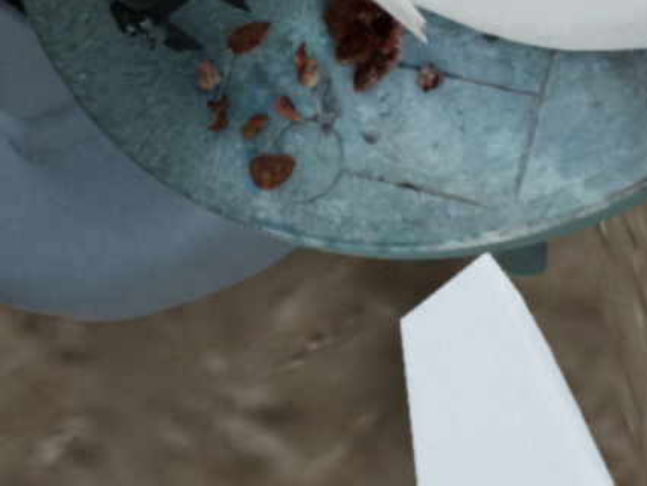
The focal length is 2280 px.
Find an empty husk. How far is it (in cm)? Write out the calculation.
Location: (242, 35)
Endpoints: (226, 49), (267, 22)
Size in the image = √((267 − 226)² + (49 − 22)²) = 49 px
Physical size ≈ 4.4 cm
Distance from the camera = focal length × physical size / size in the image = 2280 × 4.4 / 49 = 204.7 cm
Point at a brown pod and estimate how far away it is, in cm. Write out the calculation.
Location: (268, 168)
Endpoints: (249, 171), (290, 171)
Size in the image = 290 − 249 = 41 px
Physical size ≈ 3.6 cm
Distance from the camera = focal length × physical size / size in the image = 2280 × 3.6 / 41 = 200.2 cm
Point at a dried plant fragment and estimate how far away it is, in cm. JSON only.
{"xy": [312, 69], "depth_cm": 199.0}
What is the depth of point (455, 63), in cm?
194.8
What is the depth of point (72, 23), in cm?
210.5
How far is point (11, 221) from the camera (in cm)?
267.9
